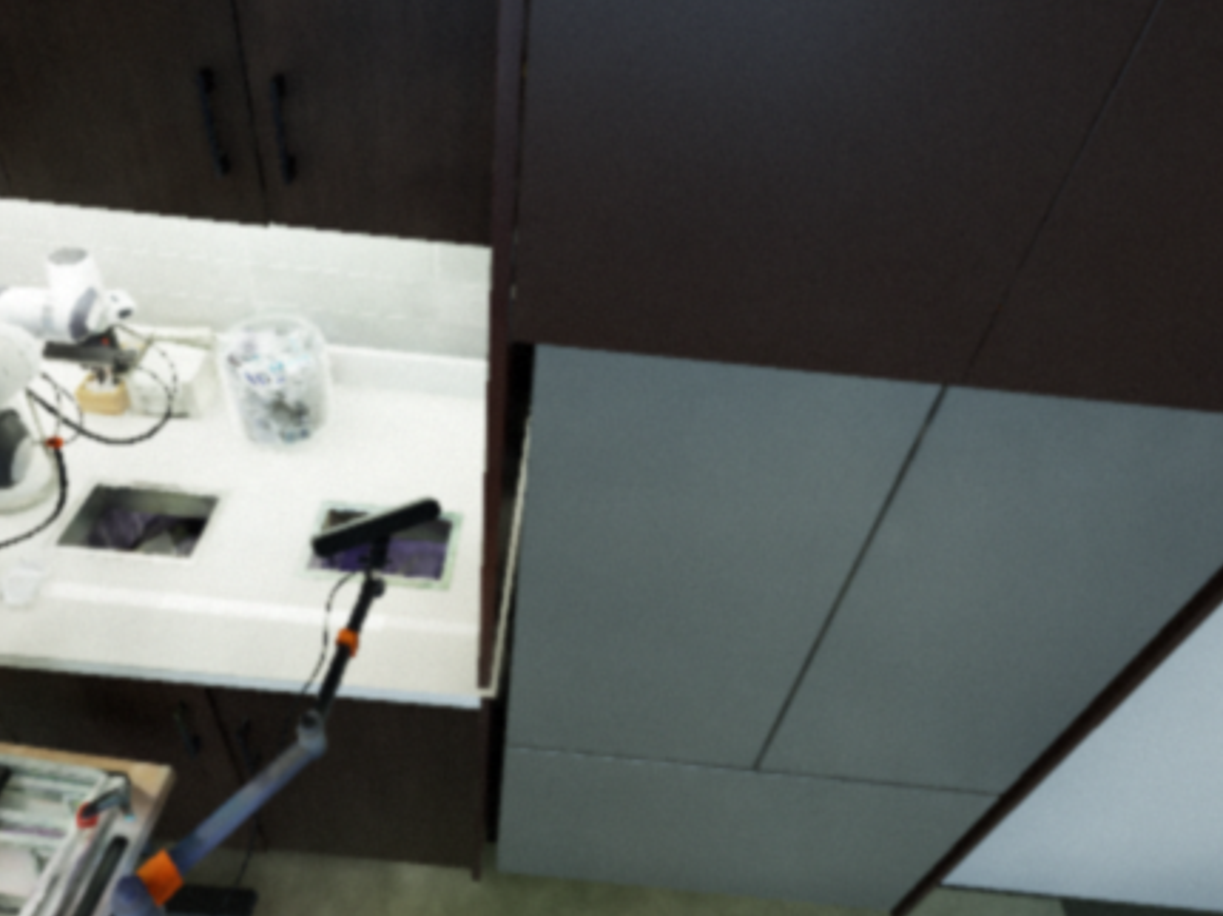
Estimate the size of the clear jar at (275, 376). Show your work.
Real size ≈ 30.4 cm
Edge pixels: (262, 307), (290, 449)
Apparent size = √((290 − 262)² + (449 − 307)²) = 145 px
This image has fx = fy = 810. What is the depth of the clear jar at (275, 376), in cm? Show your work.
Depth = focal length × real size / apparent size = 810 × 30.4 / 145 = 169.8 cm
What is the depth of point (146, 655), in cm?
135.4
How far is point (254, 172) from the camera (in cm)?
122.2
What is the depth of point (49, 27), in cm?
110.4
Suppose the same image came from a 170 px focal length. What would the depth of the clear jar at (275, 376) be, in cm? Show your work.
Depth = focal length × real size / apparent size = 170 × 30.4 / 145 = 35.6 cm
